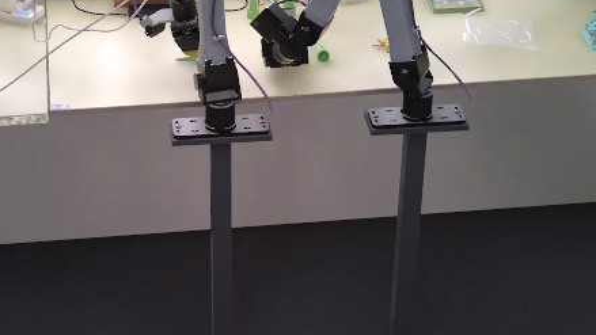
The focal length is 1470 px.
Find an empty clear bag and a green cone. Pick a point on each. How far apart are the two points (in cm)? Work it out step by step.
Empty clear bag: at (479, 31), depth ≈ 347.2 cm
Green cone: at (251, 10), depth ≈ 352.2 cm
Offset in the image plane ≈ 54.2 cm
Depth offset = 352.2 - 347.2 = 5.0 cm
Total distance = sqrt(offset in the image plane^2 + depth offset^2) = sqrt(54.2^2 + 5.0^2) = 54.4 cm
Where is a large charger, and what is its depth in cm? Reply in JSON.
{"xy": [3, 3], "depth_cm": 350.0}
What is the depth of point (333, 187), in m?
4.06
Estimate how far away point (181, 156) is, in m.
3.94
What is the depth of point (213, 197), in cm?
314.7
